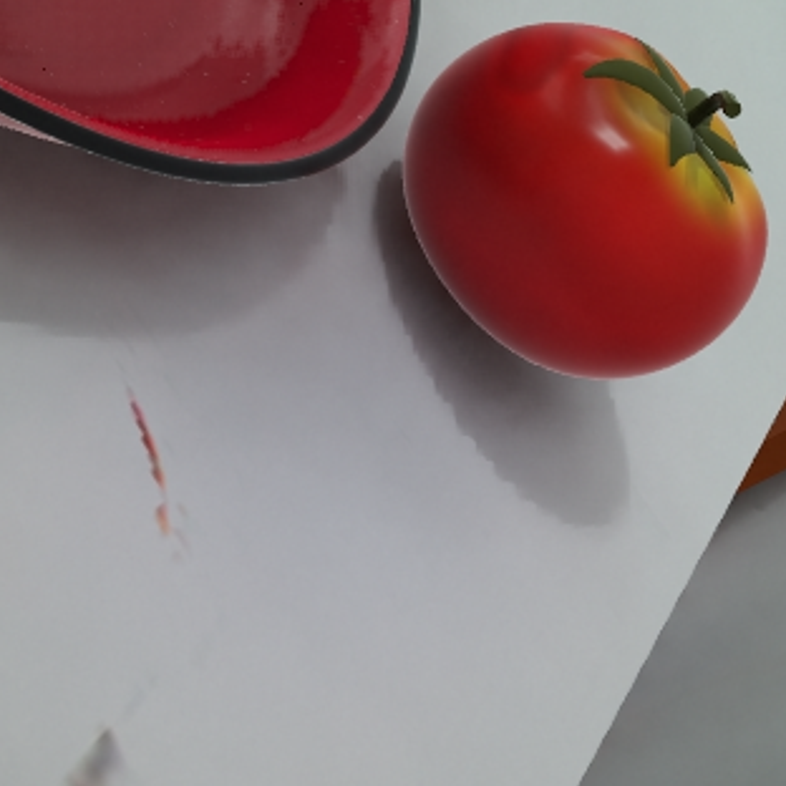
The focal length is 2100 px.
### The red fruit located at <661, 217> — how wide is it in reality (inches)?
2.6 in.

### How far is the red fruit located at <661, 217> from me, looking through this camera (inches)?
14.9 in.

